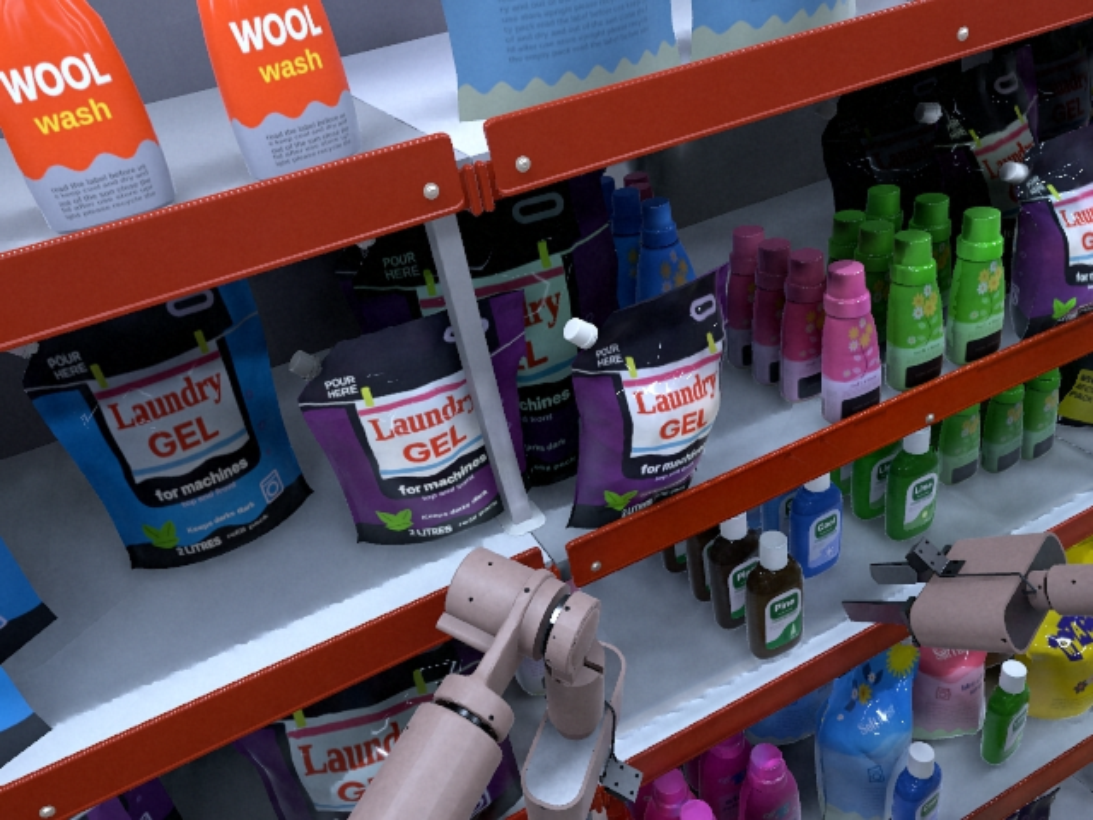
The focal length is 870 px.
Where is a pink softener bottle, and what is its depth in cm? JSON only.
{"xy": [854, 320], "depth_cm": 82.7}
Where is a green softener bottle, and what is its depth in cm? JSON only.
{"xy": [924, 359], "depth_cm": 89.3}
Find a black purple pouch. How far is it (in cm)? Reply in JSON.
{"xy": [670, 352], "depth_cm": 72.0}
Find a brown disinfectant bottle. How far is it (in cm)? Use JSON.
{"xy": [774, 626], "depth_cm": 101.4}
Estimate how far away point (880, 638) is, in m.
1.06
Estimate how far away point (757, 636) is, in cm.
102.2
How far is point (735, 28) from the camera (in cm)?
70.7
